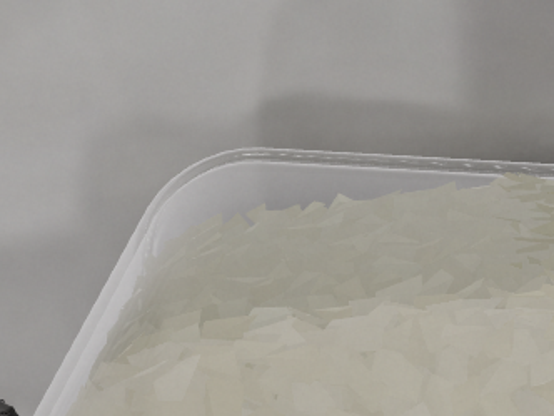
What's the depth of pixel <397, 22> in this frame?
17.0 cm

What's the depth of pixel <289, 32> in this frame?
17.4 cm

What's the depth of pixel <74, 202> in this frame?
19.1 cm

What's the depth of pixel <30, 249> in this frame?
19.6 cm

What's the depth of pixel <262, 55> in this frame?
17.6 cm

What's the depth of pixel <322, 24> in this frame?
17.3 cm

